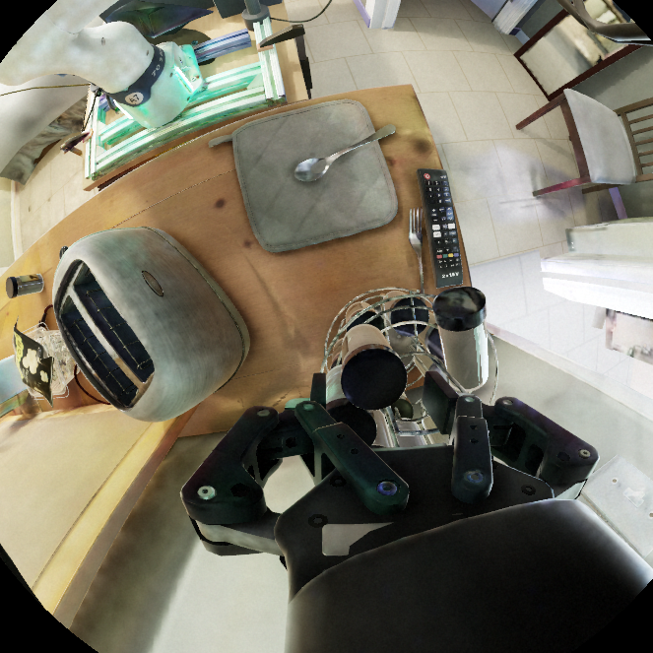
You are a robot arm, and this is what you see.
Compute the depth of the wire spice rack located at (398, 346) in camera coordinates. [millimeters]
420 millimeters
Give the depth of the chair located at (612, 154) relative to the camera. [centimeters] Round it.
62 centimeters
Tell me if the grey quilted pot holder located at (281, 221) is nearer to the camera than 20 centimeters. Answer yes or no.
no
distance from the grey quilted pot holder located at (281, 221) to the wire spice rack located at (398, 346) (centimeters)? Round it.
25 centimeters
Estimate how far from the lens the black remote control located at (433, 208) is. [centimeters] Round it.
35 centimeters
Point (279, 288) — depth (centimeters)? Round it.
41 centimeters
